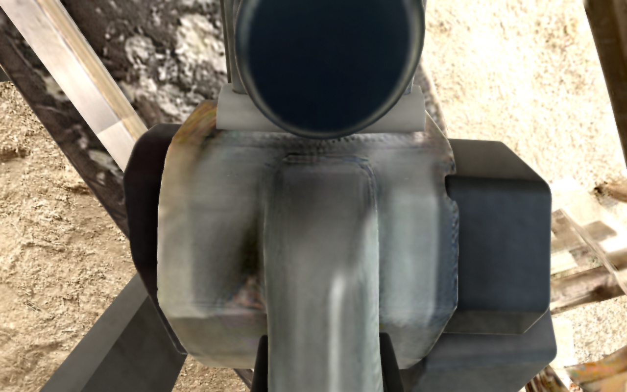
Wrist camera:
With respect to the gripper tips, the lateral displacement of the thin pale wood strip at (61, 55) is 16.7 centimeters to the left.
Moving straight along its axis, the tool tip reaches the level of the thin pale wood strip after 15.5 centimeters.
